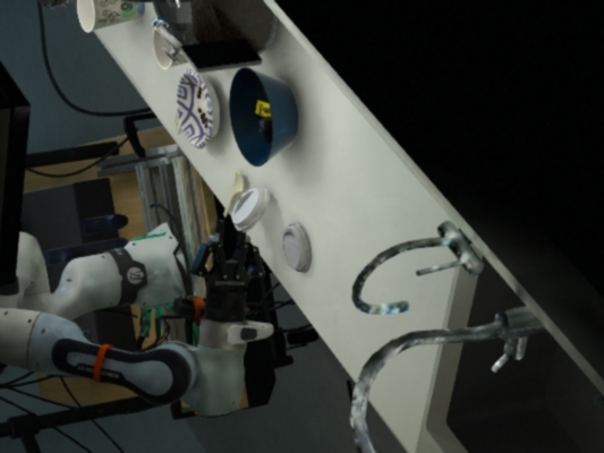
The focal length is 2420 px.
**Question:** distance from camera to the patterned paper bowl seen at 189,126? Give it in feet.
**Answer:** 15.1

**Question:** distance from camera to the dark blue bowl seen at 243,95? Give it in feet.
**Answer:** 14.1

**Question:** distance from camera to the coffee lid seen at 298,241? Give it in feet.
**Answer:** 14.0

